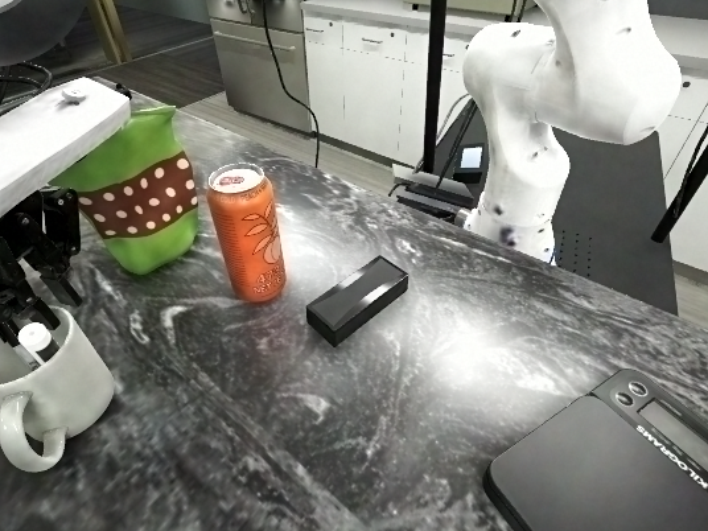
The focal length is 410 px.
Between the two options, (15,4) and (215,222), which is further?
(215,222)

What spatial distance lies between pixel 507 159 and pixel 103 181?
50.7 centimetres

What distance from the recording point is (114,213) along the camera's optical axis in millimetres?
451

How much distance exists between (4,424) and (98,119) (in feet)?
0.762

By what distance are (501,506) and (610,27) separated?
0.450m

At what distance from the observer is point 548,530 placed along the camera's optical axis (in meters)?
0.303

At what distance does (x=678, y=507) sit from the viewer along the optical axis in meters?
0.315

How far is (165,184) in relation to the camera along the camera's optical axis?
482 mm

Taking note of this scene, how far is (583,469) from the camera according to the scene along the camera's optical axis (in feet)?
1.086

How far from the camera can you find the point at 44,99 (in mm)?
235

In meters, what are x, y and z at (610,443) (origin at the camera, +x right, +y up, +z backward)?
(0.198, -0.136, -0.346)

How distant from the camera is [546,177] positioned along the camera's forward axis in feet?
1.852

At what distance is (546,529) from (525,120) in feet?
1.477

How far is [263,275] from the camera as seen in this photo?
445mm

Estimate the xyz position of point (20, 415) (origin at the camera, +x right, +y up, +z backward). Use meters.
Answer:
(-0.250, -0.109, -0.295)

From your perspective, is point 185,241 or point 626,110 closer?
point 626,110

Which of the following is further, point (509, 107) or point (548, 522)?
point (509, 107)
